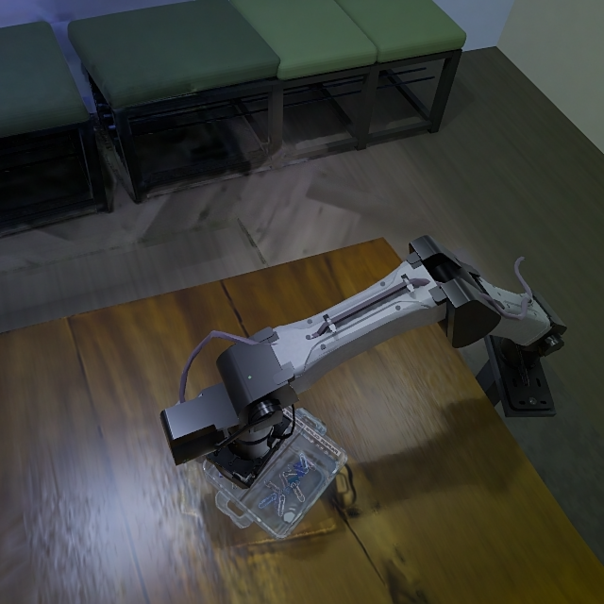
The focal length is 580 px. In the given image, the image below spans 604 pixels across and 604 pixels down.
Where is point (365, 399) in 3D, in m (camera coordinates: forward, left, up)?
(0.903, -0.099, -0.152)

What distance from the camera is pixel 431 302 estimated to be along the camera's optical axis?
0.583 m

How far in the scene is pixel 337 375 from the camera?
3.027ft

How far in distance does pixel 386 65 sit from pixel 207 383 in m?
1.604

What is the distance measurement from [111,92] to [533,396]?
1.471 meters

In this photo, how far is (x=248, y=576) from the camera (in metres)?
0.743

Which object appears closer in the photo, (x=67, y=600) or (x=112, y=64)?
(x=67, y=600)

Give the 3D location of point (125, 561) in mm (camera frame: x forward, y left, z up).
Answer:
(738, 224, -330)

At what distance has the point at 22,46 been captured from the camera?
1.780 meters

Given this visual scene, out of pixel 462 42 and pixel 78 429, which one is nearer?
pixel 78 429

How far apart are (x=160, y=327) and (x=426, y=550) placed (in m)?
0.517

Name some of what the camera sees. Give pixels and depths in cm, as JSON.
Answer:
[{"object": "green bench", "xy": [181, 75], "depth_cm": 179.4}]

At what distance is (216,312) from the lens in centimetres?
96.7

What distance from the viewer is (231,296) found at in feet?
3.242

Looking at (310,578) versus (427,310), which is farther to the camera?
(310,578)

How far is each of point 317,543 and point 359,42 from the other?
174.0cm

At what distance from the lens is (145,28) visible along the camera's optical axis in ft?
6.267

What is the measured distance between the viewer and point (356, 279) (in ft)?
3.402
